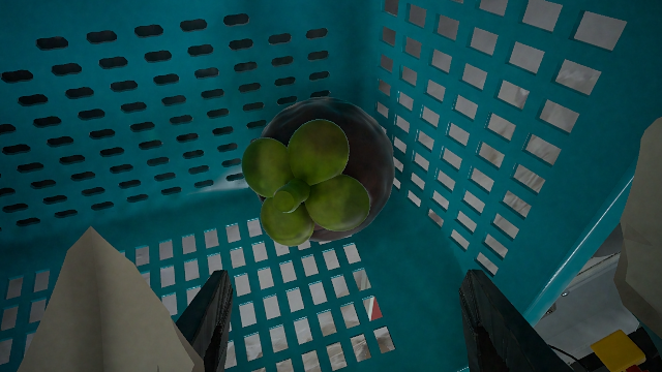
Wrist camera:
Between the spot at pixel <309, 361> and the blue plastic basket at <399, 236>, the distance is 24.3 centimetres.
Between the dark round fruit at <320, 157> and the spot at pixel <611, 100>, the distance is 7.5 centimetres.
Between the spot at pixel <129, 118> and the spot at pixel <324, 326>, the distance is 24.1 centimetres.
